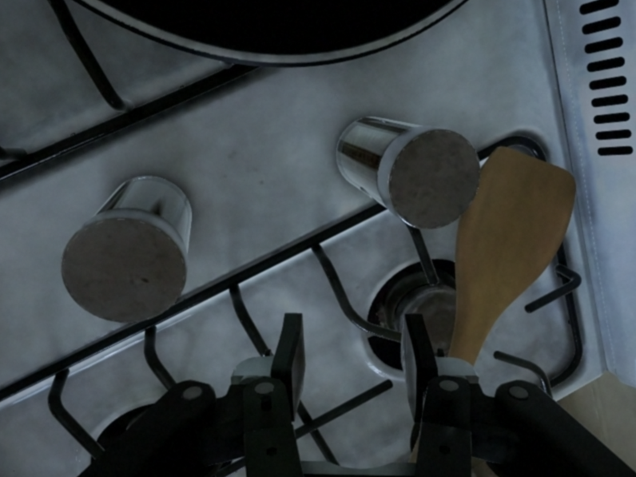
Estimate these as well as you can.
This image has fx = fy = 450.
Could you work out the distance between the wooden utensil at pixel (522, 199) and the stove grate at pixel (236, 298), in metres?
roughly 0.185m

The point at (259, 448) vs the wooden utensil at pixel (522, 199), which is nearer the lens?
the point at (259, 448)

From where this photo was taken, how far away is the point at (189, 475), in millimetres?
roughly 126mm

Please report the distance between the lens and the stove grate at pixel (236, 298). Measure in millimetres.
roughly 273mm

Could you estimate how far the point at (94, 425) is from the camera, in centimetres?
roughly 32.2cm

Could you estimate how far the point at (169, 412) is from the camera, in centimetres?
roughly 11.8cm

